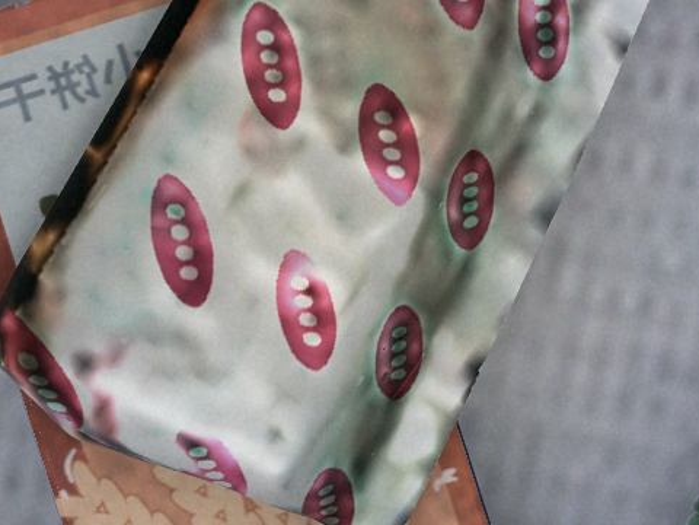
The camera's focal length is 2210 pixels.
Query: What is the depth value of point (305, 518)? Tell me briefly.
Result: Roughly 49.5 centimeters from the viewpoint.
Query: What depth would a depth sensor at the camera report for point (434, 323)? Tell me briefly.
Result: I'd estimate 48.6 centimeters.
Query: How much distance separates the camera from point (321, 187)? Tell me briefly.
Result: 46.7 centimeters from the camera.
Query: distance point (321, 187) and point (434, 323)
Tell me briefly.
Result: Best guess: 4.3 centimeters.
